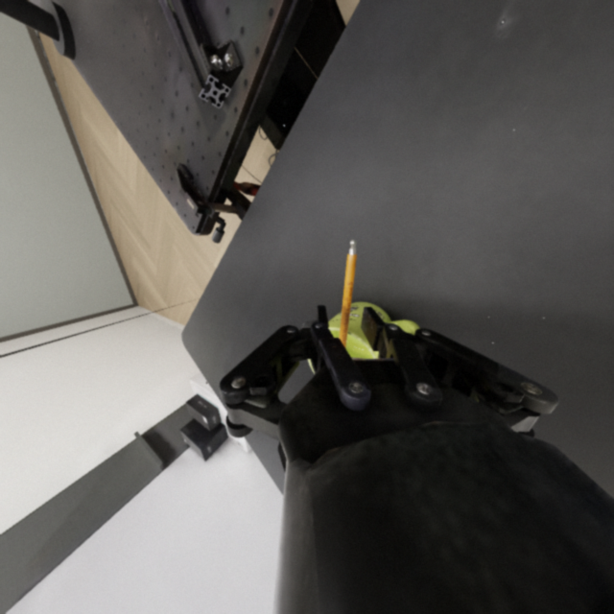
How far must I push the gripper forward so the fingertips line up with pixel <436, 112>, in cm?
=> About 7.8 centimeters.
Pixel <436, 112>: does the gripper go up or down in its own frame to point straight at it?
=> Up.
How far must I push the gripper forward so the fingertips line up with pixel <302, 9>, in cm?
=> About 14.7 centimeters.
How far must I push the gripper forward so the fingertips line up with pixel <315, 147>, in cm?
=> About 14.3 centimeters.
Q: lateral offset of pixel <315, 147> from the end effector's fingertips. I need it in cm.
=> Left 2.5 centimeters.
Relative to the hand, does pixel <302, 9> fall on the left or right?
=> Left.
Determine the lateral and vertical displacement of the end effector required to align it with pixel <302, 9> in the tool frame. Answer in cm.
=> Left 4.0 centimeters and up 28.6 centimeters.
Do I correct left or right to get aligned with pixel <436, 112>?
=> Right.
